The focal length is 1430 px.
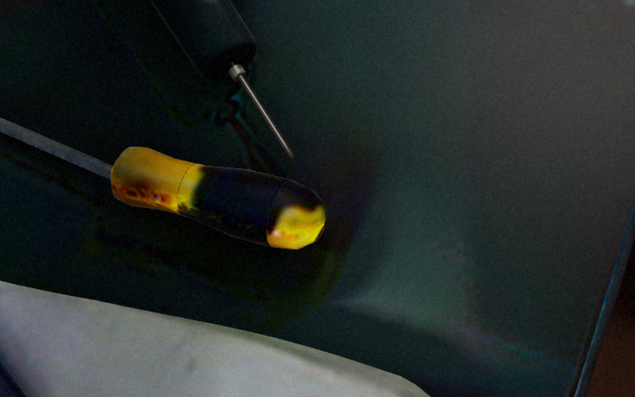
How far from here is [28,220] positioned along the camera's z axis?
660 millimetres

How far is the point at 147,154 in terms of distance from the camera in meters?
0.630

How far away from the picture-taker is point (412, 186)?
62.0cm

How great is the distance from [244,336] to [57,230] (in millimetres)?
119

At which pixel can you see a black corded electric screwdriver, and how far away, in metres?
[204,3], 0.635 metres

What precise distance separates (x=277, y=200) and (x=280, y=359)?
0.068 meters

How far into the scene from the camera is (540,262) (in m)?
0.597

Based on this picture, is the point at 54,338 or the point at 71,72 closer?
the point at 54,338

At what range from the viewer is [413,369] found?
1.961 ft

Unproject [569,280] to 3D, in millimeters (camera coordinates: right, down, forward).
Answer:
(105, 34, 592)

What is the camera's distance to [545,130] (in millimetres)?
613

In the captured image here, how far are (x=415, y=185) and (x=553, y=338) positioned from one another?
0.090 metres

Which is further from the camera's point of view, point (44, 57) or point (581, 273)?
point (44, 57)

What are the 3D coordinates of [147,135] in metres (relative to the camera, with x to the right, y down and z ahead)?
(-0.079, -0.029, 0.657)

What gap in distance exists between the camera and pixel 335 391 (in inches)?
22.43

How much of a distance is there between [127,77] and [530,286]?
8.42 inches

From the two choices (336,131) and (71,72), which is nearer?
(336,131)

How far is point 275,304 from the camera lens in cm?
62.0
